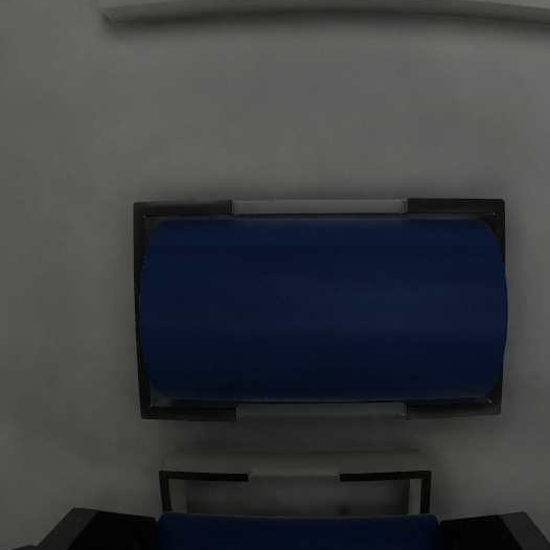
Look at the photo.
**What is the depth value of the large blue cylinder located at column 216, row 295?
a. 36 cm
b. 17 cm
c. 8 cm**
c

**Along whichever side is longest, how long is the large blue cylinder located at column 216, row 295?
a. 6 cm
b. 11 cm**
a

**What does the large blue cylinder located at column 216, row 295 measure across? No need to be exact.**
3 cm

